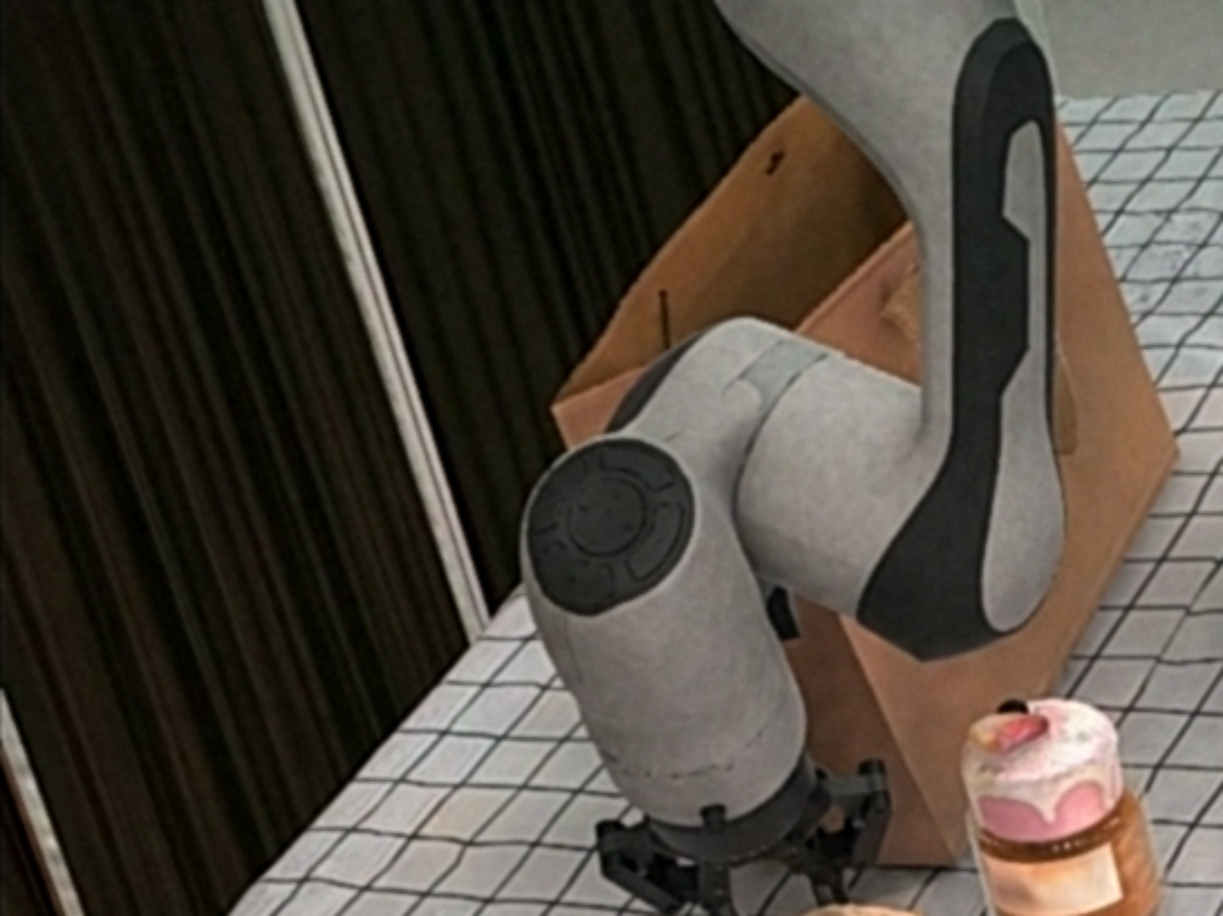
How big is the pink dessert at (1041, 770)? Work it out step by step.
Real size ≈ 7.1 cm
Endpoints: (961, 770), (1122, 770)
Apparent size = 1122 - 961 = 161 px
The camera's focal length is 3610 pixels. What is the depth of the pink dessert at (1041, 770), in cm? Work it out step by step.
Depth = focal length * real size / apparent size = 3610 * 7.1 / 161 = 159.2 cm
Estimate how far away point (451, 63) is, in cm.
243.2
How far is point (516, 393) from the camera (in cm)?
253.6
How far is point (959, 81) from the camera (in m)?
1.309
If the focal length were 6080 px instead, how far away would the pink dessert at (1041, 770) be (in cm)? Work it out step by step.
Depth = focal length * real size / apparent size = 6080 * 7.1 / 161 = 268.1 cm
